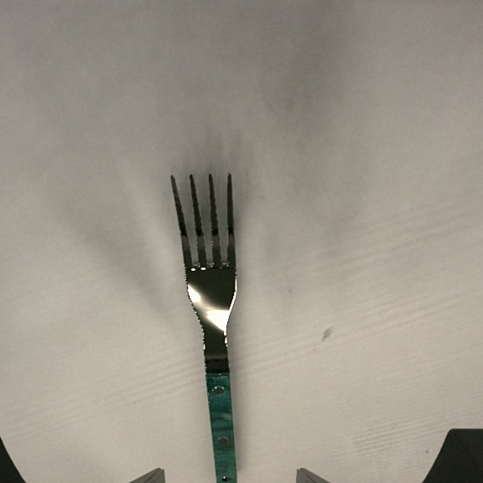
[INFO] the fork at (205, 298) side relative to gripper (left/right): left
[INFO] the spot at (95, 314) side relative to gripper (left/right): left
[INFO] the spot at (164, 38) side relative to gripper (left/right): left
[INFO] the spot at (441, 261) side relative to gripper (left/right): right
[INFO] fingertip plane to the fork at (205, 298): 5.2 centimetres
